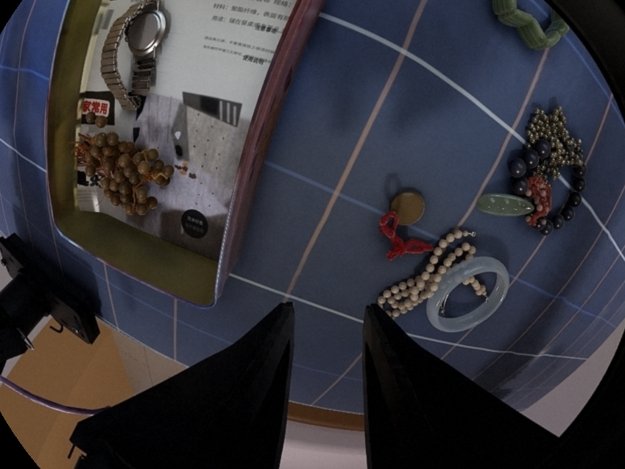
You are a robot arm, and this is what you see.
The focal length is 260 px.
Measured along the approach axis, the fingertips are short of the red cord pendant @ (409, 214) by 8.1cm.
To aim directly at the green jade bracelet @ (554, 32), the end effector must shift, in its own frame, up.
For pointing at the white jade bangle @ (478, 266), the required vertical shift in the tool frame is down.
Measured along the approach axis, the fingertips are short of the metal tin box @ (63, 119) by 4.6cm.
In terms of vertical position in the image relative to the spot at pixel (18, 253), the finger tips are further down.
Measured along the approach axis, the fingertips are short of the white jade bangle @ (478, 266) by 6.7cm.
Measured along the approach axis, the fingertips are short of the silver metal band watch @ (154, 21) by 6.6cm.
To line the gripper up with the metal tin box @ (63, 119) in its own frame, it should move 18.3cm to the left and 9.4cm up.
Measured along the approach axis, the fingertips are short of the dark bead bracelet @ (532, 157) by 7.2cm.
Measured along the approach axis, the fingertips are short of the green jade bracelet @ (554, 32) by 6.2cm.
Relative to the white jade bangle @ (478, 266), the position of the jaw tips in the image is lower.
